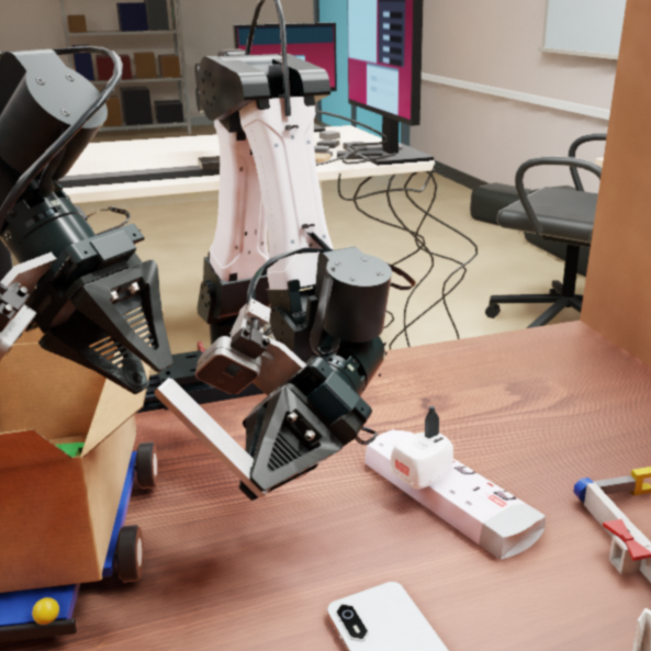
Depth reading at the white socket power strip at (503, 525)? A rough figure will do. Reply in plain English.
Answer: About 27 inches from the camera.
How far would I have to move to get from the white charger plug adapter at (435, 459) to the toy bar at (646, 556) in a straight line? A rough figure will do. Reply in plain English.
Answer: ~8 inches
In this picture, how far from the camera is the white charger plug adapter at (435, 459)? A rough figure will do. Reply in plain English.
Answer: Maybe 29 inches.
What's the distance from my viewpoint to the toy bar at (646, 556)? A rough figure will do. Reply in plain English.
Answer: About 25 inches from the camera.
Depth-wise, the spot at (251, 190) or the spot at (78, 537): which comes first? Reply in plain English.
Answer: I'd say the spot at (78, 537).
